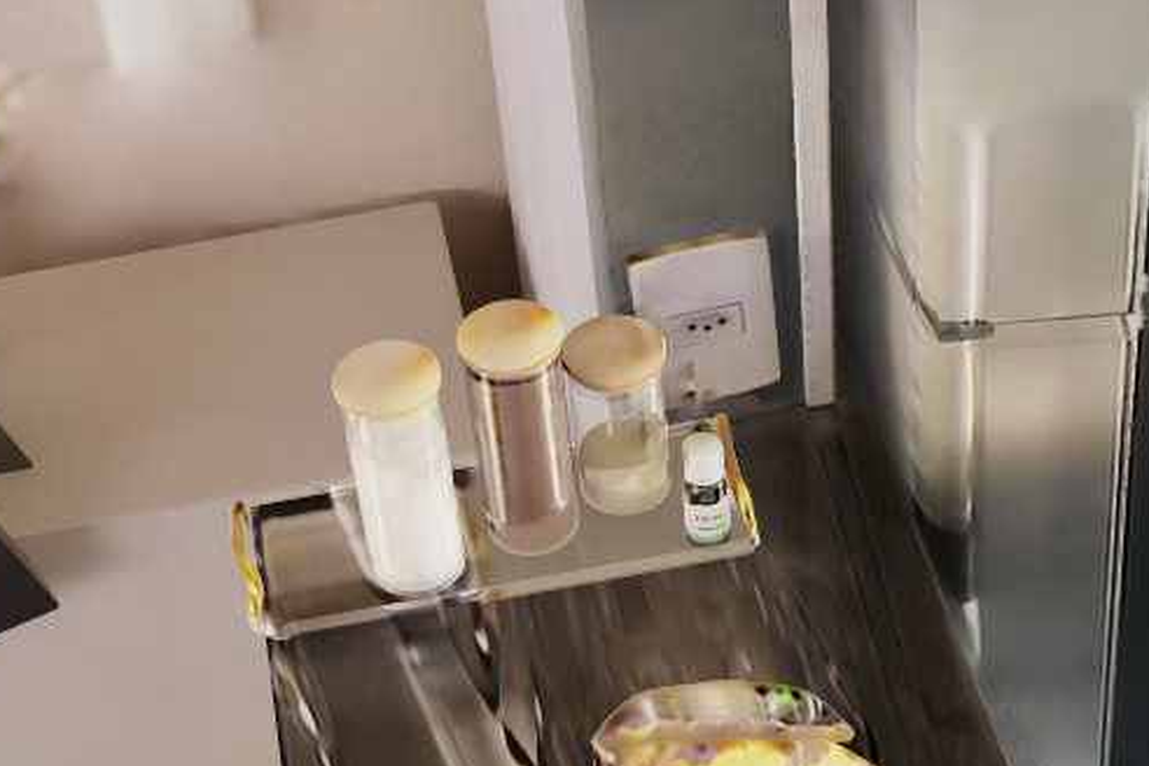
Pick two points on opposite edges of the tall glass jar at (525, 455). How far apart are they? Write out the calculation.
Physical span ≈ 5.6 cm
Endpoints: (476, 461), (572, 450)
Span in the image = sqrt((572 - 476)^2 + (461 - 450)^2) = 97 px
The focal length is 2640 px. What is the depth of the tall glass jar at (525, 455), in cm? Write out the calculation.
Distance from the camera = focal length * physical span / span in the image = 2640 * 5.6 / 97 = 152.4 cm
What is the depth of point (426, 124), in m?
2.329
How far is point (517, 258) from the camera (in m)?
2.442
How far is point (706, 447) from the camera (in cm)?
151.7
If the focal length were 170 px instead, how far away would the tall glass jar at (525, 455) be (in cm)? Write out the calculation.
Distance from the camera = focal length * physical span / span in the image = 170 * 5.6 / 97 = 9.8 cm
